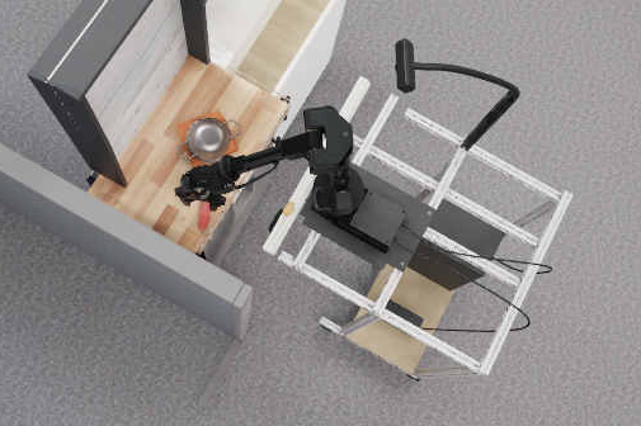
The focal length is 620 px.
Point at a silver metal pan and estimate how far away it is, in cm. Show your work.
Pixel: (211, 140)
Edges: (207, 162), (210, 117)
Span in the image = sqrt((210 - 207)^2 + (162 - 117)^2) = 45 px
Actual span ≈ 9.4 cm
Depth = focal length * actual span / span in the image = 620 * 9.4 / 45 = 129.5 cm
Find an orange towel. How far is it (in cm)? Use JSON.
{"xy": [182, 128], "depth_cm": 135.4}
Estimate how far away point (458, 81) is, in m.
2.118
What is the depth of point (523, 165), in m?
2.074
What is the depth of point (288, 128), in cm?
202.7
